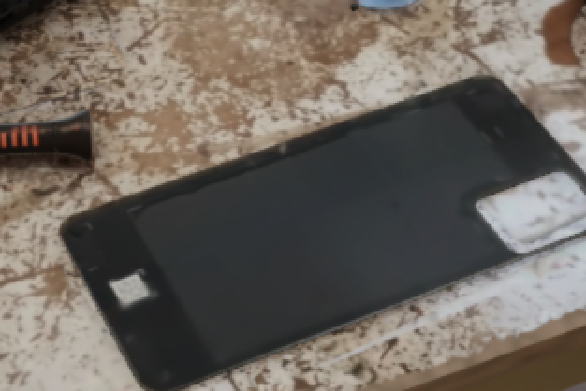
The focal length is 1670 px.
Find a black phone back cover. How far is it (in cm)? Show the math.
Pixel: (255, 240)
Edges: (99, 312), (557, 140)
Apparent span = √((557 - 99)² + (312 - 140)²) = 489 px
Physical span ≈ 15.5 cm
Distance = focal length · physical span / apparent span = 1670 · 15.5 / 489 = 52.9 cm
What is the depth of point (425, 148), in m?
0.518
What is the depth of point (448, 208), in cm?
50.0
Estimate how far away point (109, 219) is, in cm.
50.5
